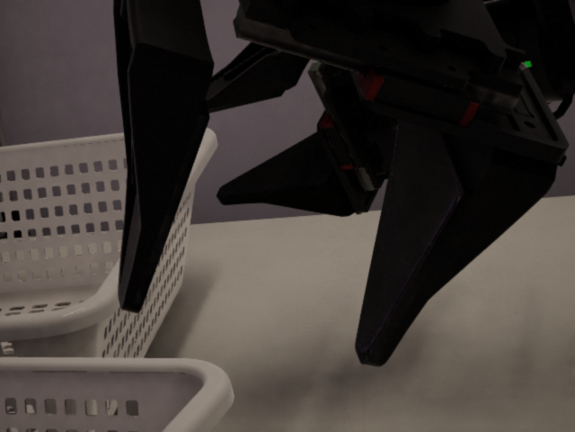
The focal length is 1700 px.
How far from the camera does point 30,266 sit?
3.914 ft

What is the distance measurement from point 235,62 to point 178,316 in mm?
245

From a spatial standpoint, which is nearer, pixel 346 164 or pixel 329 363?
pixel 346 164

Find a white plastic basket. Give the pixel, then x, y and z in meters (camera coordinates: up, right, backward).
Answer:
(163, 400), at (-0.083, -0.056, -0.763)

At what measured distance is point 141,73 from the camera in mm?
429

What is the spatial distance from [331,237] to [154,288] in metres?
0.223

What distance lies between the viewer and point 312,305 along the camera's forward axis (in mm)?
1110

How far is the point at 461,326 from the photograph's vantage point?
103.8cm

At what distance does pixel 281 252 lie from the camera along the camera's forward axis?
122.1 cm

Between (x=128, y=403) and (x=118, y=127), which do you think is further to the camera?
(x=118, y=127)

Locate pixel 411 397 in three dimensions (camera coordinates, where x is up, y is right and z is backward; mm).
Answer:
(-101, 69, -949)

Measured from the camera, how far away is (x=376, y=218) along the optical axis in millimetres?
1263

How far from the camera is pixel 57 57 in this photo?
54.43 inches

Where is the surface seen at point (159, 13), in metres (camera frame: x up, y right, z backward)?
(0.053, -0.034, -0.450)

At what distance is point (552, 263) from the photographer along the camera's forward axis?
1118mm

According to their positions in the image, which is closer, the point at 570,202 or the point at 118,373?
the point at 118,373

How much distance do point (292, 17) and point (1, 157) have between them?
2.574 feet

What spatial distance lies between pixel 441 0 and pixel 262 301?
0.679 metres
